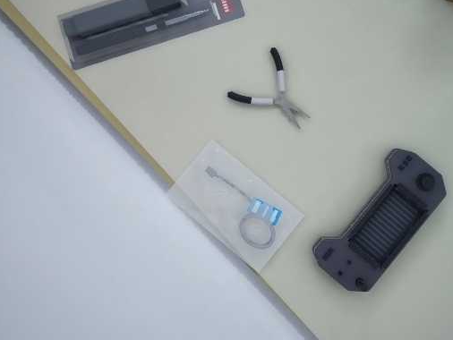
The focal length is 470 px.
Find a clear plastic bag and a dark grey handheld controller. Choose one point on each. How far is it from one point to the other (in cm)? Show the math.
Clear plastic bag: at (219, 197), depth ≈ 70.8 cm
Dark grey handheld controller: at (338, 256), depth ≈ 67.6 cm
Offset in the image plane ≈ 19.2 cm
Depth offset = 70.8 - 67.6 = 3.2 cm
Total distance = √(offset in the image plane² + depth offset²) = √(19.2² + 3.2²) = 19.5 cm
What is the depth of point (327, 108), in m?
0.728
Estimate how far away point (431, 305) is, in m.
0.701
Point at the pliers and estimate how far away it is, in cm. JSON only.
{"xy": [250, 99], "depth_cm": 71.8}
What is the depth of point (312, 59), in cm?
73.4
